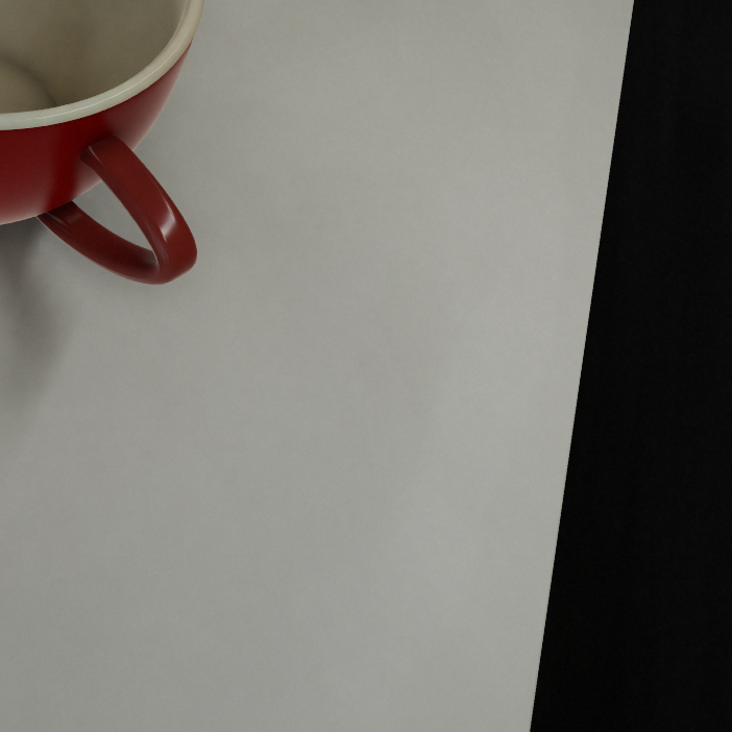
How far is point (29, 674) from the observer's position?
18.2 centimetres

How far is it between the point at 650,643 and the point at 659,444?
0.260 metres

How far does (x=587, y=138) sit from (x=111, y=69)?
0.510 feet

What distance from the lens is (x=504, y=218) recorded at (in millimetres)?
282

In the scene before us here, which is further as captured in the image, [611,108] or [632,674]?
[632,674]

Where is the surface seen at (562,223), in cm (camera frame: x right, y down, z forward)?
(5.8, -4.2, 28.9)

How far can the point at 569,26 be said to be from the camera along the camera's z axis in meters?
0.337

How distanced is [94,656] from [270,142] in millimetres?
143

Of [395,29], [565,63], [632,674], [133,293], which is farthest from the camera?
[632,674]

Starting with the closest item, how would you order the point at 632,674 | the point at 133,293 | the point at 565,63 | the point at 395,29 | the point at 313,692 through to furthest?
the point at 313,692, the point at 133,293, the point at 395,29, the point at 565,63, the point at 632,674

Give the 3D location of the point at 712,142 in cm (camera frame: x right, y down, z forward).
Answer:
(56.0, -36.2, 158.3)

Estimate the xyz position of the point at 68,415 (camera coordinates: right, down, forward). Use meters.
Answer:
(-0.064, 0.011, 0.208)

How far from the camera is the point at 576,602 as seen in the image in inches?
43.00

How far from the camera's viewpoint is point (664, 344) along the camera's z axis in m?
1.329

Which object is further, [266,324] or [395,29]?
[395,29]

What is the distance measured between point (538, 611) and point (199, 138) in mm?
148

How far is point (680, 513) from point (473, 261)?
1018 mm

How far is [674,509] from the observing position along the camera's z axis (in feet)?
3.940

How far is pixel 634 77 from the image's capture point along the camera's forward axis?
1.595 meters

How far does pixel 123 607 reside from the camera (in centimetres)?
19.4

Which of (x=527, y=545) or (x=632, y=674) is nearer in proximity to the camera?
(x=527, y=545)

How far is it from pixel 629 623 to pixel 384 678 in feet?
3.181

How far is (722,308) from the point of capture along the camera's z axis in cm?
140.2
